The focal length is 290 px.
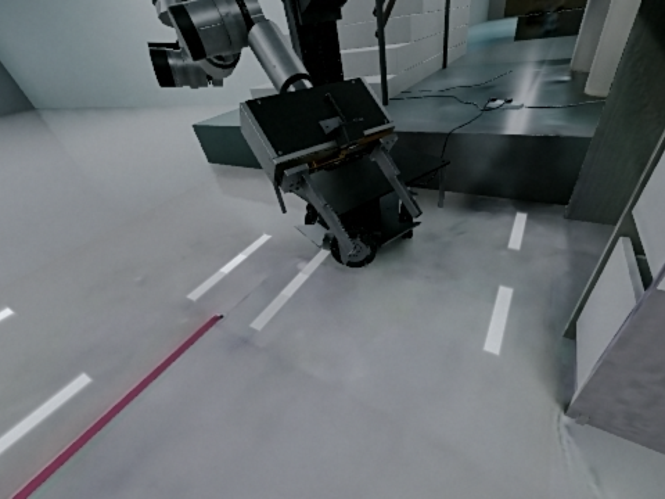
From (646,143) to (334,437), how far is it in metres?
1.293

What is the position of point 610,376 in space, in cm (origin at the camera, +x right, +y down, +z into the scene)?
(50.1, 22.8, 47.3)

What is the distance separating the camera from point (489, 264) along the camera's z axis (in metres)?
0.995

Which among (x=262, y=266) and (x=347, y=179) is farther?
(x=262, y=266)

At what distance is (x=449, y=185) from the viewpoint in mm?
1425

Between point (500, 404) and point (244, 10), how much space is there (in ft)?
2.834

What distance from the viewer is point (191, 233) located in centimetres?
156.2

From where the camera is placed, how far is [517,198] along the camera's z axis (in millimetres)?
1278

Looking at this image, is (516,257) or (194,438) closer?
(194,438)

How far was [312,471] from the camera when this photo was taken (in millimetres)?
626

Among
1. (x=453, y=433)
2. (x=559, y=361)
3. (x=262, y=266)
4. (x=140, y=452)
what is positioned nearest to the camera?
(x=453, y=433)

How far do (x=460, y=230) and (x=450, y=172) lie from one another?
0.370 metres

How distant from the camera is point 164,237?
1.577m

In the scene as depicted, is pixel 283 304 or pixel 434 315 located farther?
pixel 283 304

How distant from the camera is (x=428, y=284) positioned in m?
0.975

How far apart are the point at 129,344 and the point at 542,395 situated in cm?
122.0

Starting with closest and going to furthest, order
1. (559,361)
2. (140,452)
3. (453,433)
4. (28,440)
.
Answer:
(453,433) → (559,361) → (140,452) → (28,440)

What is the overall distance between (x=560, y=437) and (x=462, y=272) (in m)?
0.528

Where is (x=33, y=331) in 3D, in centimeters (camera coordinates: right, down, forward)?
(-107.3, 29.9, 117.2)

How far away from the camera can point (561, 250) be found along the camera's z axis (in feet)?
3.213

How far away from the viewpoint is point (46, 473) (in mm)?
751

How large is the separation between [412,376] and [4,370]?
1291 millimetres

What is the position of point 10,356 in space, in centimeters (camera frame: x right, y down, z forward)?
(-107.0, 36.0, 109.1)
